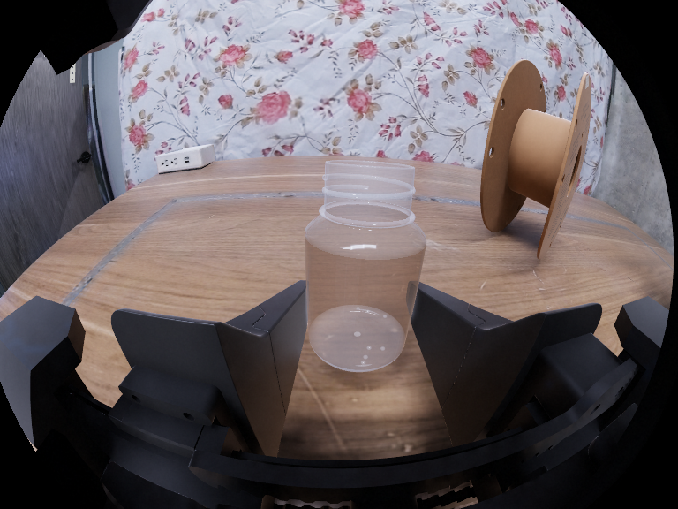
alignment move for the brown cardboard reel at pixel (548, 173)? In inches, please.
The offset is 6.9 inches right and 2.6 inches up.
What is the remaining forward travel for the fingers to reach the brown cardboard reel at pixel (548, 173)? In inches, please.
Approximately 2.7 inches.
